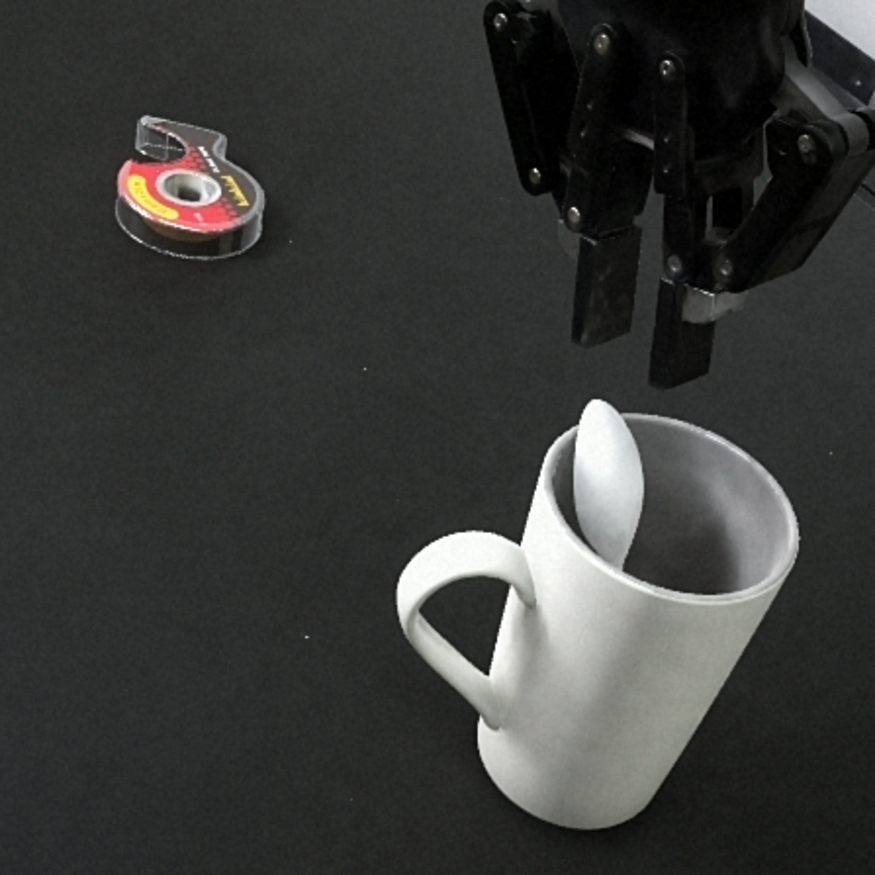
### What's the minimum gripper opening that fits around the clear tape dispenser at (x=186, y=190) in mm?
69

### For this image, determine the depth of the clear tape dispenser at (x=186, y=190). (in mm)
792

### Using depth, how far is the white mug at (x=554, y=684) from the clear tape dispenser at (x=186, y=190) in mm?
365

